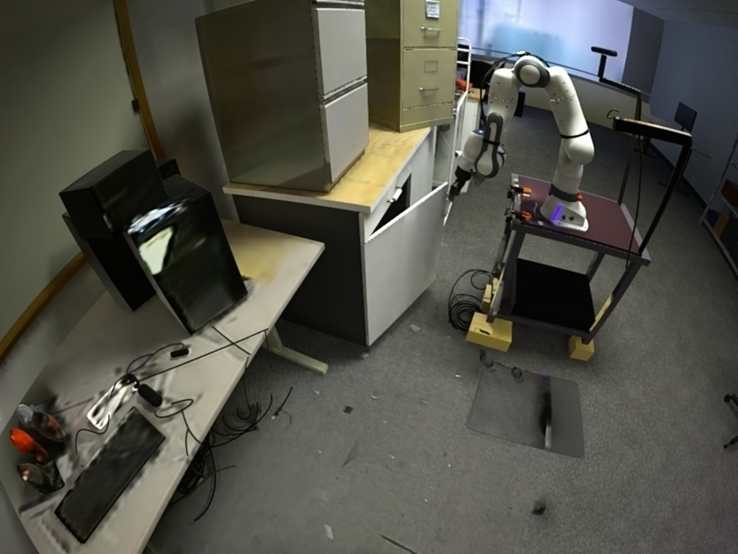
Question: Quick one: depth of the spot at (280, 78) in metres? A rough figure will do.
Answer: 0.85

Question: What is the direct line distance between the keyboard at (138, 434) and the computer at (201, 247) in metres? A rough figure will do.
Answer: 0.53

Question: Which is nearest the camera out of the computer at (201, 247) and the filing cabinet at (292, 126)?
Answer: computer

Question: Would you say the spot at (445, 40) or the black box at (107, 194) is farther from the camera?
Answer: spot at (445, 40)

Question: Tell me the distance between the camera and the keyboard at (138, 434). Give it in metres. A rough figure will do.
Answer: 0.62

